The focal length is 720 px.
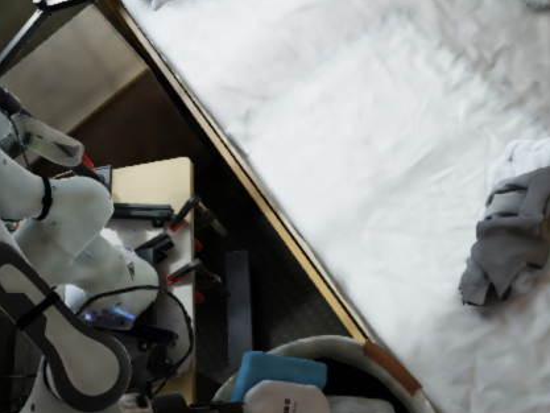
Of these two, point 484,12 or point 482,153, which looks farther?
point 484,12

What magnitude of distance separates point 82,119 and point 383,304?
1.030 metres

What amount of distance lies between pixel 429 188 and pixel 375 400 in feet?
1.912

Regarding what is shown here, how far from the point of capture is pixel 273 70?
1.923 m

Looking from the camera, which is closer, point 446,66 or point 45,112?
point 446,66

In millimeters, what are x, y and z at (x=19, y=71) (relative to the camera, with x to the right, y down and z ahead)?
(-796, -419, 2196)

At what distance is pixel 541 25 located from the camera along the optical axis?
1774 millimetres

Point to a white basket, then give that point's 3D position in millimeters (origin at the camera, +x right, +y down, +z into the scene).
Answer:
(368, 362), at (166, 277, 1294)

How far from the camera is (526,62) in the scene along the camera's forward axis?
5.743ft

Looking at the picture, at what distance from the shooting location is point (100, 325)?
1.558m

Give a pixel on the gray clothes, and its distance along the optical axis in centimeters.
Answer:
(507, 230), 152.5 centimeters

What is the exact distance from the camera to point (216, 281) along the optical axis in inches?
66.81

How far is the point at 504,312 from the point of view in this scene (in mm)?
1525

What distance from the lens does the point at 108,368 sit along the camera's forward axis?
35.45 inches

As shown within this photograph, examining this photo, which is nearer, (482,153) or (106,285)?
(106,285)

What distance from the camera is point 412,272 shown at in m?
1.611

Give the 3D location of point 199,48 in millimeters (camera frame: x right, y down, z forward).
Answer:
(-211, -443, 2006)

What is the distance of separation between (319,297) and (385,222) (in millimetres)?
711

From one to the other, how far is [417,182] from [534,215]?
0.289 meters
